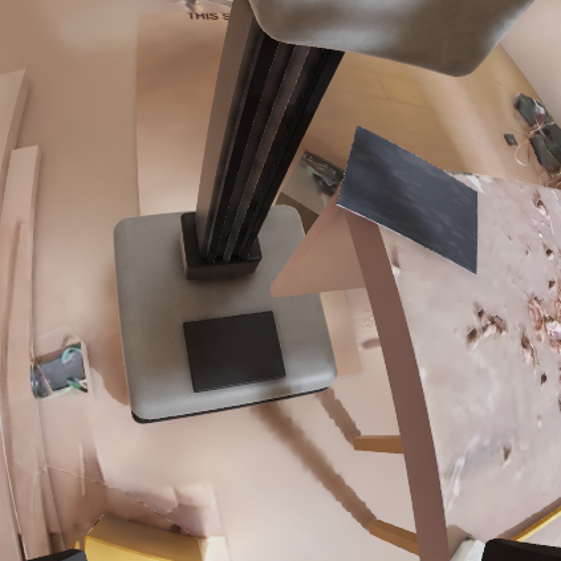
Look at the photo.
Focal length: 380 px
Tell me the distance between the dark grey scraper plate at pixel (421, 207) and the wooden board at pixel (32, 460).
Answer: 952 millimetres
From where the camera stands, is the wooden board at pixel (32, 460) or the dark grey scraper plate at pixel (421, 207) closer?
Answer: the dark grey scraper plate
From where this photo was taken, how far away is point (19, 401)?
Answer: 749 millimetres
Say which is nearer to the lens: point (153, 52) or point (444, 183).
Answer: point (444, 183)
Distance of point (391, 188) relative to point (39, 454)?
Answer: 929 millimetres
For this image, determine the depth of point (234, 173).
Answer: 489 millimetres
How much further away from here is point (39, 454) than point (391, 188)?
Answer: 432 millimetres
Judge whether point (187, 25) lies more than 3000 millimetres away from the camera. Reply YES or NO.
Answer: NO
